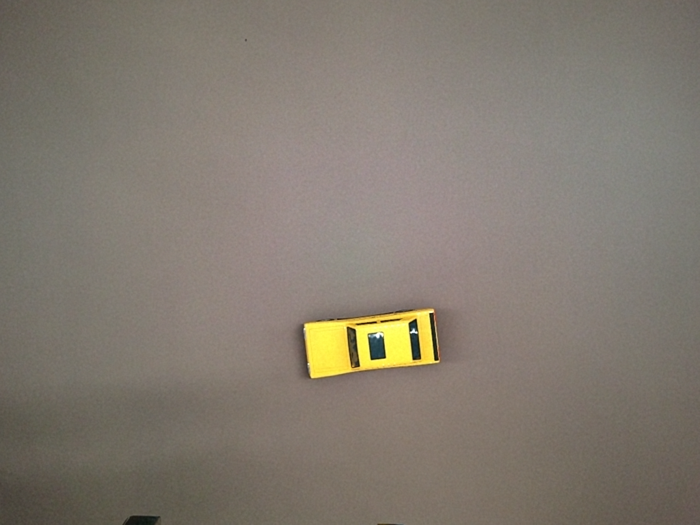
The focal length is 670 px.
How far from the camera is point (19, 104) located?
22.00 inches

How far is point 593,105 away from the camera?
0.579m

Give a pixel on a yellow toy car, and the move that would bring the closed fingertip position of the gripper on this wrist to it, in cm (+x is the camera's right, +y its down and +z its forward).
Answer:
[357,353], offset (2.4, 0.3, 38.2)

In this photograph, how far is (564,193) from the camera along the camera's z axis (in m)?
0.579

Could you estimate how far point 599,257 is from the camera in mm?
582

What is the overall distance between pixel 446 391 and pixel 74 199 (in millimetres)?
354

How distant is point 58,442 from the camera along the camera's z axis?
565mm

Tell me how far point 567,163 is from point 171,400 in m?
0.396

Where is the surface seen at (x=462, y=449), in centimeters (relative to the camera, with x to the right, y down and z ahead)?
(9.7, 16.2, 58.0)

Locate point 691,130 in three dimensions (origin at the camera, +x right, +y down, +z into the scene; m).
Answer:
(0.297, -0.115, 0.583)

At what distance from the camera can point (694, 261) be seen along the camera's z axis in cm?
58.5

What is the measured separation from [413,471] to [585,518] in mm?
157

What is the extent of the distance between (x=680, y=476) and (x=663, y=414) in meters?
0.057

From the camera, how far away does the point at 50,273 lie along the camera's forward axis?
562 mm

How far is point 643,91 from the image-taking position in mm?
581
